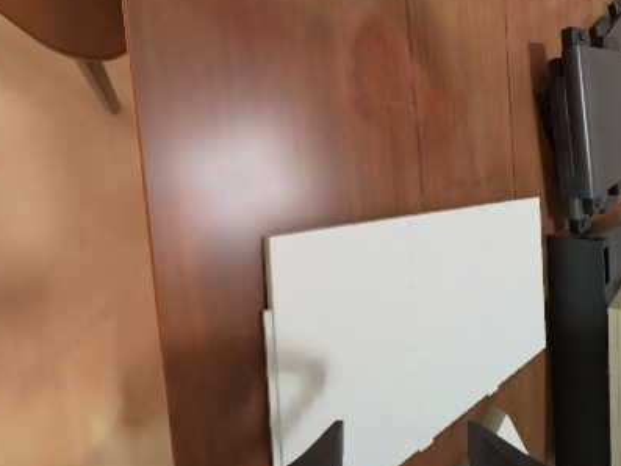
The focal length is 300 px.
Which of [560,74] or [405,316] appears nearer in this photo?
[405,316]

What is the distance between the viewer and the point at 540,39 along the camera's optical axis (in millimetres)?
260

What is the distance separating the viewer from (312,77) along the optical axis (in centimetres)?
16.7

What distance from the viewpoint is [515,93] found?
0.249m

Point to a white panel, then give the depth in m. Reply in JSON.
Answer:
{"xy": [454, 280], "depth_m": 0.220}

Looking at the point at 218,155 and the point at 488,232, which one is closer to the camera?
the point at 218,155

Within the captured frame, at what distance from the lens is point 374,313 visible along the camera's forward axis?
0.629 ft

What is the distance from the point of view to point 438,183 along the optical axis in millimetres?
217

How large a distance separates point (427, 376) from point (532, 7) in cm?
39.1

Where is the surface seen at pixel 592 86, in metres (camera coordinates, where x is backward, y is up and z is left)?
(-0.226, 0.150, -0.289)

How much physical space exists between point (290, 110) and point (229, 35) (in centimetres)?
4.5

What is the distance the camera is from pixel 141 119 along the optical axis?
142 mm

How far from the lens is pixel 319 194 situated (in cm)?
17.8

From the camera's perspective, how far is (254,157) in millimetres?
161

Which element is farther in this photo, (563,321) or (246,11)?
(563,321)

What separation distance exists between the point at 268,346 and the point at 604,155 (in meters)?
0.375

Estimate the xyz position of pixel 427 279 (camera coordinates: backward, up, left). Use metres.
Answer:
(-0.208, -0.032, -0.087)

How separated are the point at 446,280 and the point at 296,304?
0.392 ft
